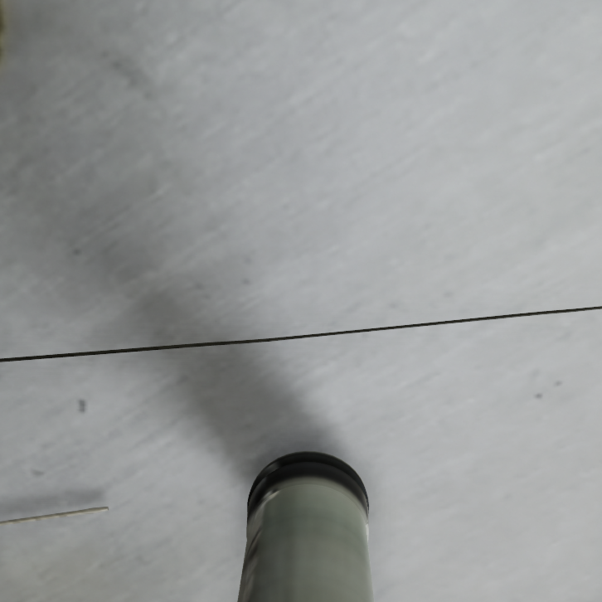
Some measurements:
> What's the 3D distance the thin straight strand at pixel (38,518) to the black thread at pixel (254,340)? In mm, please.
Roughly 65 mm.
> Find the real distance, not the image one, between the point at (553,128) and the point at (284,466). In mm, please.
Roughly 64 mm.
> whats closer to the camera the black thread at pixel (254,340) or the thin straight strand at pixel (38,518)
The black thread.
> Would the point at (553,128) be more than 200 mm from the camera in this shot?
No.
